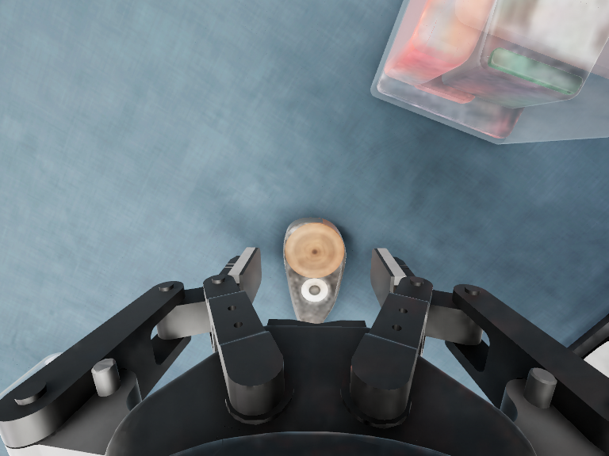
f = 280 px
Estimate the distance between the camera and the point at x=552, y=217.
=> I'd estimate 16.9 cm.
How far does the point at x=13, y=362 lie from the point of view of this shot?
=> Estimated at 21.0 cm.
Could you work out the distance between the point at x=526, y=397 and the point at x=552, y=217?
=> About 15.0 cm, straight-line.
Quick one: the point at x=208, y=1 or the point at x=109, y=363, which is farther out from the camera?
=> Farther: the point at x=208, y=1
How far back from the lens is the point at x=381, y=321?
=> 7.6 cm, roughly.
